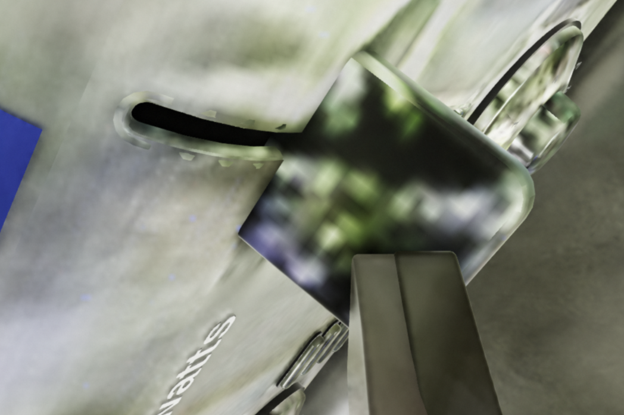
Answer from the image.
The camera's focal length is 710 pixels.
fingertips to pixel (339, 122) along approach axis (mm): 15
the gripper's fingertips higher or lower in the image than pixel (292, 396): higher
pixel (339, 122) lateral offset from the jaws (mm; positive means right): -7
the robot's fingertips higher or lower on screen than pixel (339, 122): lower
